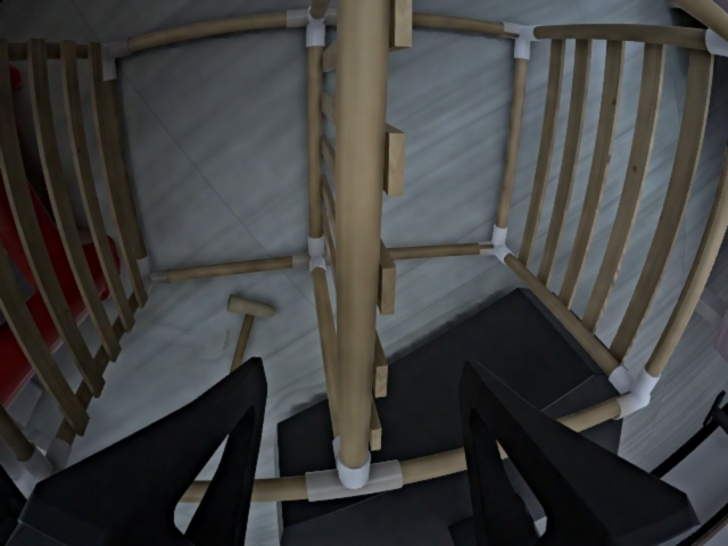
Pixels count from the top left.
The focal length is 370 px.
d(the light wooden mallet at pixel [250, 306], the wooden slat shelf rack at pixel [362, 42]) = 46.4 cm
the light wooden mallet at pixel [250, 306] camera depth = 51.6 cm
the wooden slat shelf rack at pixel [362, 42] depth value = 9.9 cm
depth of pixel [299, 489] = 22.0 cm
pixel [79, 173] distance from pixel [236, 472] = 34.4 cm
